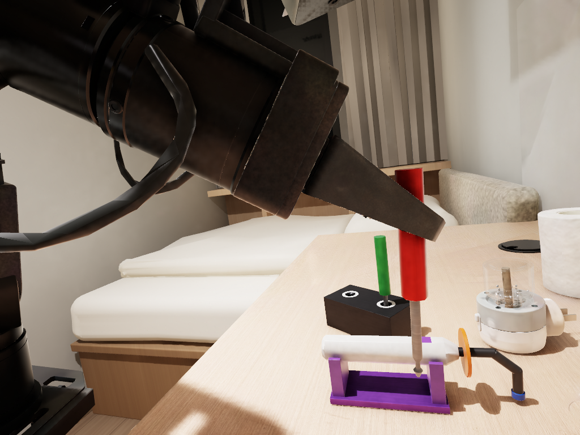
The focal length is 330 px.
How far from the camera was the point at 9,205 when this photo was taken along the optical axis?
0.955ft

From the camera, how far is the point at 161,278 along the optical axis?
4.983 feet

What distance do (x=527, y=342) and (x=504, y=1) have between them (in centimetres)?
100.3

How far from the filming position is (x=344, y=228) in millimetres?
1749

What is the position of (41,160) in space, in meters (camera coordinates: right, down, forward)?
(-1.041, -0.239, 1.383)

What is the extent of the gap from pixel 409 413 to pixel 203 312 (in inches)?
40.40

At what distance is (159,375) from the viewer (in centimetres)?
130.6

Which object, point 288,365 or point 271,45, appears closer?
point 271,45

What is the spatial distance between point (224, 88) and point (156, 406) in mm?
306

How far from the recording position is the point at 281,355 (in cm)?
36.1

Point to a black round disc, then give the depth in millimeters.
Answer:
(519, 243), 622 millimeters

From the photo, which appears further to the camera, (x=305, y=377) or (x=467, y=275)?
(x=467, y=275)

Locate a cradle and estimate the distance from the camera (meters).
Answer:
(372, 384), 0.286 meters

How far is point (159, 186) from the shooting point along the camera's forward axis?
0.09 meters

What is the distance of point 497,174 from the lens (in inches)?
43.69

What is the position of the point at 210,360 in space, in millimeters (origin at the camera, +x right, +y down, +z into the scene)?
(-89, 161, 372)

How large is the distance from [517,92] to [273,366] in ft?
3.12

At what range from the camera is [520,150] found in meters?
0.89

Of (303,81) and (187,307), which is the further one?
(187,307)
